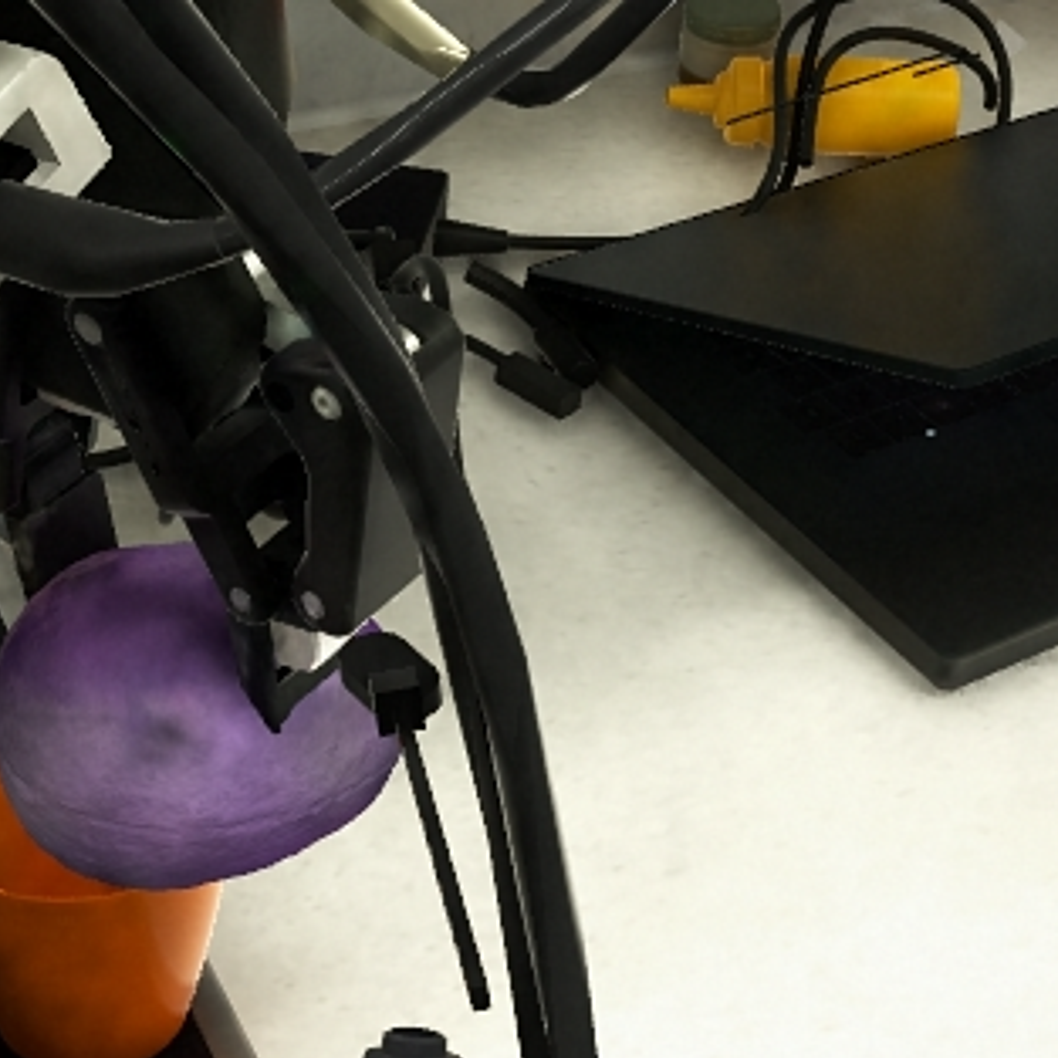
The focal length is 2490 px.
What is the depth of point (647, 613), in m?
0.776
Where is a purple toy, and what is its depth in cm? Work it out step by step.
Location: (187, 768)
Opposite edges: (21, 612), (296, 855)
Span in the image = sqrt((296 - 21)^2 + (855 - 612)^2) = 367 px
Real span ≈ 7.2 cm
Distance = focal length * real span / span in the image = 2490 * 7.2 / 367 = 48.9 cm
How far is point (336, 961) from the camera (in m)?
0.663
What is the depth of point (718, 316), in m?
0.785
